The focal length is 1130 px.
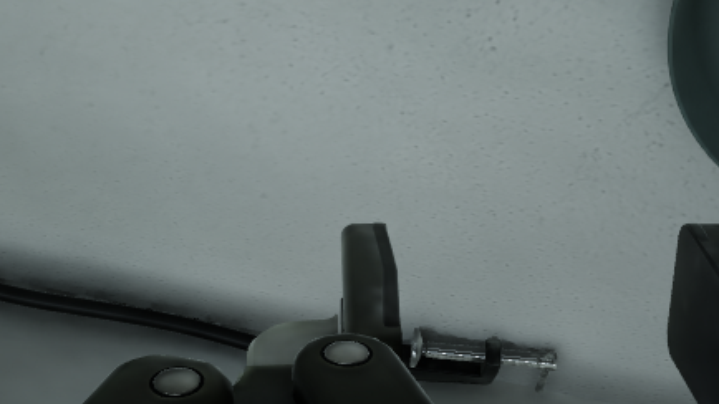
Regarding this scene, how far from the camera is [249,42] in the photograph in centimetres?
49.3

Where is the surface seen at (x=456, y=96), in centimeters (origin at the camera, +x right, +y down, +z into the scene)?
(4.3, -4.7, 50.0)

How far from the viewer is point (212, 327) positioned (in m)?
0.679

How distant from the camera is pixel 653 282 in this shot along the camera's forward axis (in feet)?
1.927

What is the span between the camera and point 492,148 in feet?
1.717

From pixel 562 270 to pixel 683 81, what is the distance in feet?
0.607

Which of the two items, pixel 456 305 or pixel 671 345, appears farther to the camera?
pixel 456 305

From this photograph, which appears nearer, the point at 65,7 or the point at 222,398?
the point at 222,398

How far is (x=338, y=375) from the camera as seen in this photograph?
121 mm

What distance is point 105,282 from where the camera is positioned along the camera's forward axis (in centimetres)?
67.8

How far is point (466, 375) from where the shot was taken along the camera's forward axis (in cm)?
66.0

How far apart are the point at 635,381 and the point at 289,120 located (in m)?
0.278

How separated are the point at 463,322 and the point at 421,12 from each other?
0.238 m

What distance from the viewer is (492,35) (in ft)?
1.532

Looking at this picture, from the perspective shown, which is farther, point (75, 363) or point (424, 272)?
point (75, 363)

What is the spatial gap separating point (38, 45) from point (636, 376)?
38.4cm

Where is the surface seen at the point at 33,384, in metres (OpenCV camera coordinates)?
(-0.190, 0.107, 0.656)

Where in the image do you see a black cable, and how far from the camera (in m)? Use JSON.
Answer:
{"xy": [88, 305], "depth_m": 0.667}
